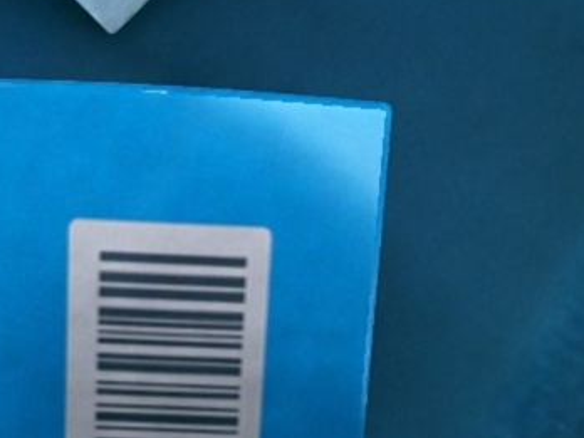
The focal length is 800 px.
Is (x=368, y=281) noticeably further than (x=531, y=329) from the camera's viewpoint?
No

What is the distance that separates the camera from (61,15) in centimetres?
26.9

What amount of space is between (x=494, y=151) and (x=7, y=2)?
0.178m

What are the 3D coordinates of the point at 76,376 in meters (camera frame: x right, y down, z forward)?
(-0.029, 0.021, 0.104)

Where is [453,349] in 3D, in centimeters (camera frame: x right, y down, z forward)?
(6.0, 4.9, 30.4)

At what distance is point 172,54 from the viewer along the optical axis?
27.6cm

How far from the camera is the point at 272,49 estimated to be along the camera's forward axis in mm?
280

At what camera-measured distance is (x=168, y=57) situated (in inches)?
10.85

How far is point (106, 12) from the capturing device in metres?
0.230

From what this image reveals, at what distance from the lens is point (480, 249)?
0.984ft

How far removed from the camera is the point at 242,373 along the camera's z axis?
4.17 inches

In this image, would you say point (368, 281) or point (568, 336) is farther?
point (568, 336)

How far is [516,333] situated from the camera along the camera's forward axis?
306 millimetres

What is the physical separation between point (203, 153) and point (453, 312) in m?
0.217

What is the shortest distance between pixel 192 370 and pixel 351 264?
0.083 feet

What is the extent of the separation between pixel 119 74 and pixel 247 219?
0.185 meters

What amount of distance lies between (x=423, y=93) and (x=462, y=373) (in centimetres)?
10.5

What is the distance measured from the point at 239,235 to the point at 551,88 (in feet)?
0.728

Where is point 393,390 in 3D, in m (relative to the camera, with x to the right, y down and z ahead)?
(0.038, 0.064, 0.302)

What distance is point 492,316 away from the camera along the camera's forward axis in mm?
304
